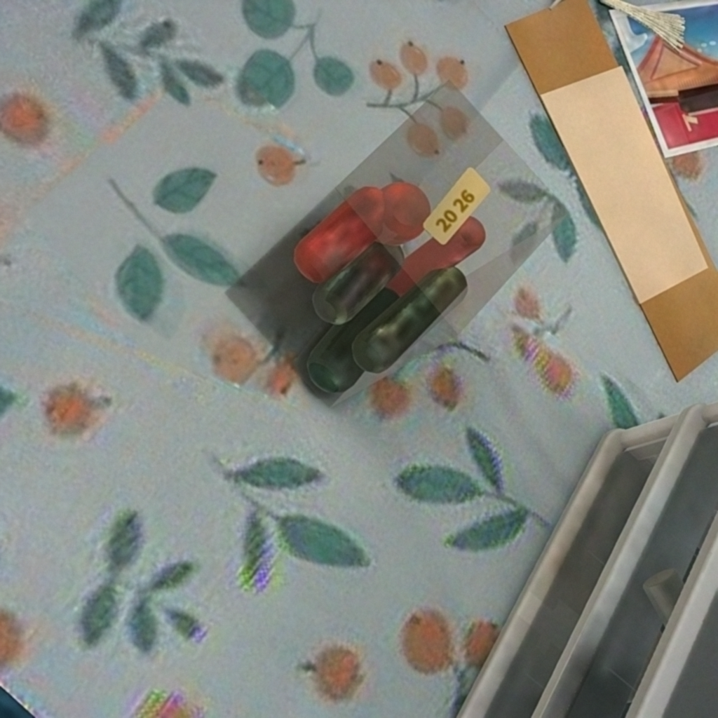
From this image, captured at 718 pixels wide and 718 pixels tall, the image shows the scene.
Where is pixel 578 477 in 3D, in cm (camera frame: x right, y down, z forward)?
(11.2, 6.1, 65.5)

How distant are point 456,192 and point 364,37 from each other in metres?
0.178

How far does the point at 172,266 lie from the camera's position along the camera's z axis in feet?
1.897

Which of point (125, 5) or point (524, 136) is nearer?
point (125, 5)

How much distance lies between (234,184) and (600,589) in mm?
249

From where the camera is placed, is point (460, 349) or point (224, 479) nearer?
point (224, 479)

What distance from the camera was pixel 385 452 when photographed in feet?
1.990

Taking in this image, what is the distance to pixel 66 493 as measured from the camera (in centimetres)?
53.1

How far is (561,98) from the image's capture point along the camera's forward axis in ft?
2.335

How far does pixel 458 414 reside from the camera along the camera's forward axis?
631mm

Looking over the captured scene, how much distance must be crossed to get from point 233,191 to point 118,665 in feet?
0.728

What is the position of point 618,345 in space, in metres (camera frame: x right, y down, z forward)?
(0.139, -0.007, 0.690)

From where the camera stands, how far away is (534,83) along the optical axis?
2.317 ft

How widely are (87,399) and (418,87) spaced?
25.0cm

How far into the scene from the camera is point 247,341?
58.7cm

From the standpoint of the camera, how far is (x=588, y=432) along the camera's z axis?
0.666 meters

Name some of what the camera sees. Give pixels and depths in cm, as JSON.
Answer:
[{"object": "bookmark", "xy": [680, 261], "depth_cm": 72.3}, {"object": "clear box", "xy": [409, 253], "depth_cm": 49.9}]

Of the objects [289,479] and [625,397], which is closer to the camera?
[289,479]
